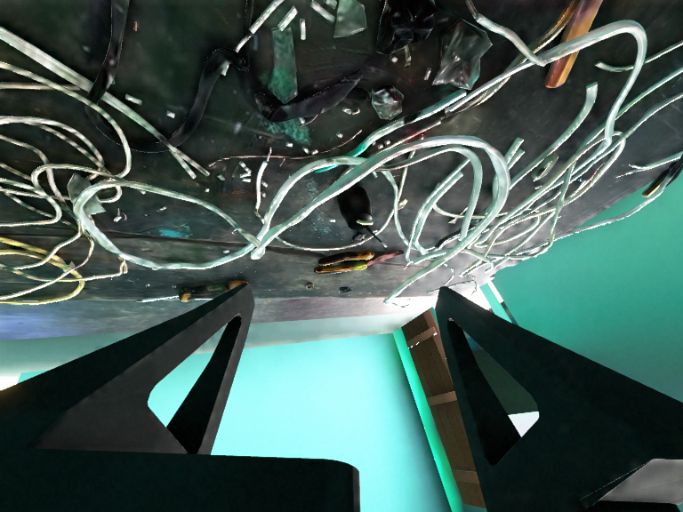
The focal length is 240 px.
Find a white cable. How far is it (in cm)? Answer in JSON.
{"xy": [369, 165], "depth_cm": 13.9}
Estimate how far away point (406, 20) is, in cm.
17.0
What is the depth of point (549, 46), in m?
0.222
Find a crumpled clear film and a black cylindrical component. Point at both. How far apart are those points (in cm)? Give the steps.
Crumpled clear film: at (456, 66), depth ≈ 21.6 cm
Black cylindrical component: at (355, 213), depth ≈ 28.7 cm
Gap across the image ≈ 14.7 cm
Depth gap = 28.7 − 21.6 = 7.1 cm
Distance = √(gap across the image² + depth gap²) = √(14.7² + 7.1²) = 16.3 cm
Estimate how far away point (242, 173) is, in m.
0.261
